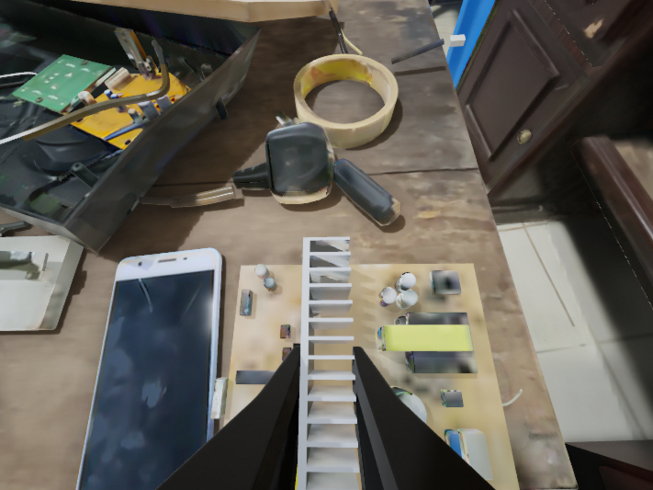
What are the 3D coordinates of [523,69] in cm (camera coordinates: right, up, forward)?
(35.8, 31.9, 52.2)

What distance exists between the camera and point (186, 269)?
7.33 inches

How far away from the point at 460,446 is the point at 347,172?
0.523ft

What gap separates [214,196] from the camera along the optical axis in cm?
20.4

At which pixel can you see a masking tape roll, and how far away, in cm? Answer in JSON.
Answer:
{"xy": [338, 71], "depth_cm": 25.8}

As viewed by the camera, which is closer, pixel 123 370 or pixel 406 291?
pixel 406 291

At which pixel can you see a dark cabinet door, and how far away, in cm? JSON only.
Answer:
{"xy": [523, 81], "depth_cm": 52.6}

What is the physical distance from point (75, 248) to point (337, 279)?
0.644 feet

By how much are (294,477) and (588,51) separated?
577 millimetres

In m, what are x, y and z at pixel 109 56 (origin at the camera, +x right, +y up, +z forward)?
(-0.219, 0.190, 0.280)

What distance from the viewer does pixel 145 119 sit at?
0.209m

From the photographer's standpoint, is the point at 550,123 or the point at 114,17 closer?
the point at 114,17

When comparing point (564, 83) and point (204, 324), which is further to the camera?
point (564, 83)

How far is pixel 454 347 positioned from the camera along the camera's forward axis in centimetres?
10.9

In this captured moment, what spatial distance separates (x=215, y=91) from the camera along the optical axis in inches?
8.16

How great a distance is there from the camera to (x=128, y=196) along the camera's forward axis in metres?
0.193

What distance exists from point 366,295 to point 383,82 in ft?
0.649

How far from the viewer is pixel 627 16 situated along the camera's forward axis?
0.340 meters

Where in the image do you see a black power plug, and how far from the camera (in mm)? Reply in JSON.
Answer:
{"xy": [312, 161], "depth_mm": 201}

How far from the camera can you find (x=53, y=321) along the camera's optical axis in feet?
0.588
